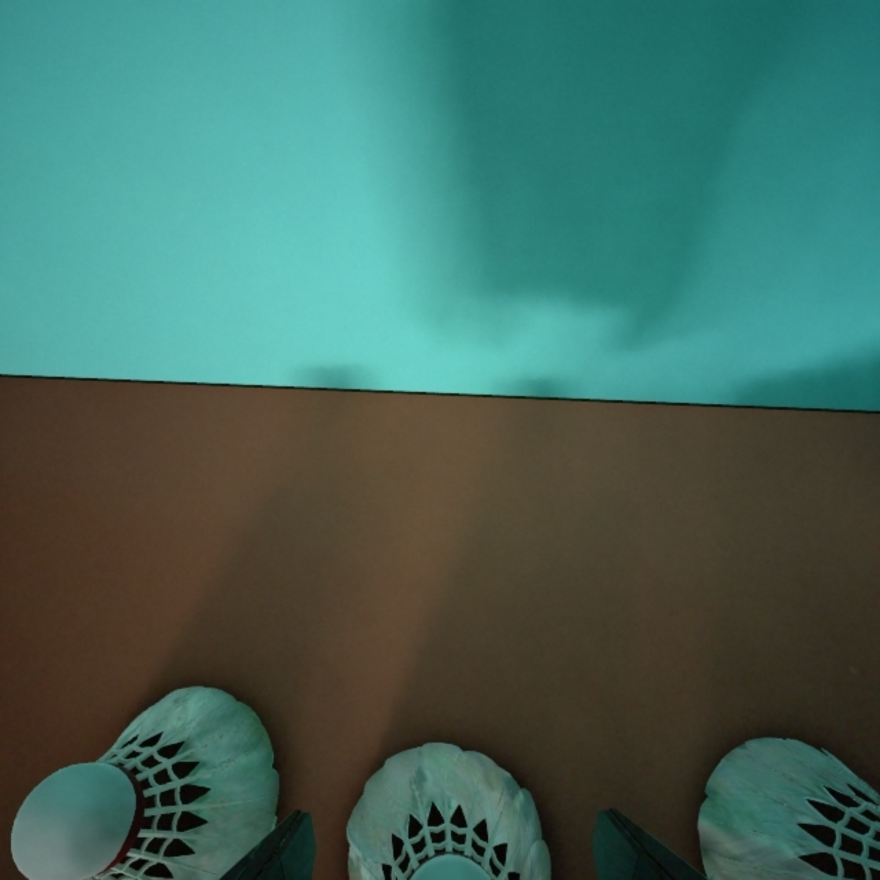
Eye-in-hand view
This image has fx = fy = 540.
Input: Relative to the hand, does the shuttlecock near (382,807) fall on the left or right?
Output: Left.
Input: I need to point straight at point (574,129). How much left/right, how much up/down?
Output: 36 mm to the right; 116 mm up.
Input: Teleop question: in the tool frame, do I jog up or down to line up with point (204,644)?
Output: Down.
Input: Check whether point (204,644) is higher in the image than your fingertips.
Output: Yes.
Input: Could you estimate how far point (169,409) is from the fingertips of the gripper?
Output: 221 mm.
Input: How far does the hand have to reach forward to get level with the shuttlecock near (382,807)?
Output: 40 mm.
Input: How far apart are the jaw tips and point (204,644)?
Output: 137 mm.
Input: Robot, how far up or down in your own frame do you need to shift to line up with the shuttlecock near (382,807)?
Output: 65 mm down.
